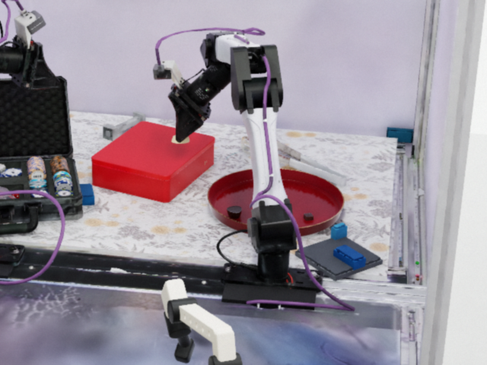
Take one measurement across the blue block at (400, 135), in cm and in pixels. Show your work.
Actual size ≈ 6.3 cm
Edge pixels: (386, 134), (412, 136)
Size in pixels = √((412 - 386)² + (136 - 134)²) = 26 px
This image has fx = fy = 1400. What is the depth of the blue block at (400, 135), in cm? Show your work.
Depth = focal length · actual size / size in pixels = 1400 · 6.3 / 26 = 339.2 cm
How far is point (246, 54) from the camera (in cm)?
275.6
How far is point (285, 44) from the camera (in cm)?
340.2
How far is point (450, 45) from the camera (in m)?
2.781
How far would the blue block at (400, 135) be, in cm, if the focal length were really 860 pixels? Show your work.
Depth = focal length · actual size / size in pixels = 860 · 6.3 / 26 = 208.4 cm
